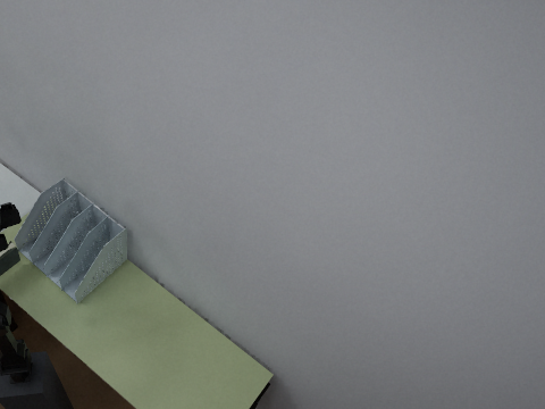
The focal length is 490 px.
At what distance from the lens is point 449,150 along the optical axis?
0.847 meters

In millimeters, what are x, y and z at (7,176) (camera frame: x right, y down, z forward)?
(-1159, -122, 2132)

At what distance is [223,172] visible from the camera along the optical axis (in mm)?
1264

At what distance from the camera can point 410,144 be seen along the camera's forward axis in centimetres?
88.5

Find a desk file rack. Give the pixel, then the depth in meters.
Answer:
(85, 250), 1.822 meters

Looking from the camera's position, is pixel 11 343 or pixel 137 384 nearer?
pixel 11 343

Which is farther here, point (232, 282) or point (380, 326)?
point (232, 282)

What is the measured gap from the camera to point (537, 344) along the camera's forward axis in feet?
3.304

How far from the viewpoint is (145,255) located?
6.212ft

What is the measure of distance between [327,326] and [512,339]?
0.530m

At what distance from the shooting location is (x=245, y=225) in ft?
4.453

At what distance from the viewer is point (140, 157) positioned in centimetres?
146.0

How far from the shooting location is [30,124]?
1.770 meters

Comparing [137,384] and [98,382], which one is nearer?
[137,384]

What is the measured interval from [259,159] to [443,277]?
1.570 feet

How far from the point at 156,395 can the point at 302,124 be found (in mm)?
1187

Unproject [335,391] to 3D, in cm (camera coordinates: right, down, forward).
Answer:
(21.2, 63.0, 166.9)

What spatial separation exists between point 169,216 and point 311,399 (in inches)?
34.02
